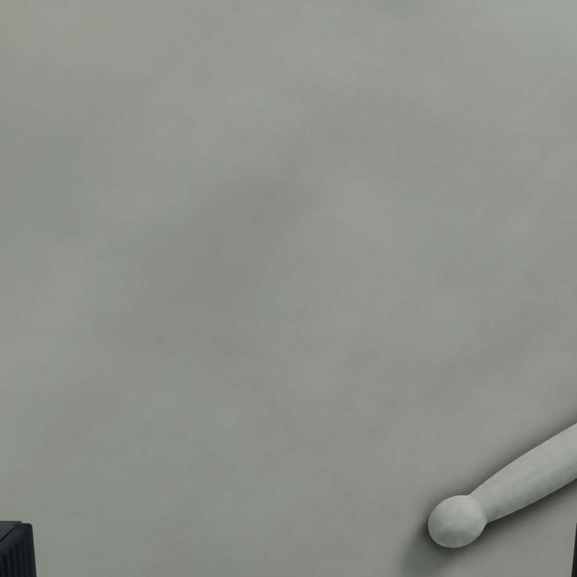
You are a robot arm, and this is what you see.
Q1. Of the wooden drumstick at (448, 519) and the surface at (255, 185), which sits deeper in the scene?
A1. The surface at (255, 185).

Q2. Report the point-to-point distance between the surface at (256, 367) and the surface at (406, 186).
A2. About 96mm.

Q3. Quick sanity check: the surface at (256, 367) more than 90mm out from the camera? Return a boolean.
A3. True

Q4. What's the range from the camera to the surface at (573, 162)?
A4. About 252mm.

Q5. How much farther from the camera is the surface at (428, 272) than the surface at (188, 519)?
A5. About 36mm.

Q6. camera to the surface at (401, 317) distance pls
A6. About 224mm.

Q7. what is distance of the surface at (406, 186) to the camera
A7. About 245mm.

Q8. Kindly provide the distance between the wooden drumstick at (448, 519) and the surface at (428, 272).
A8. About 91mm.

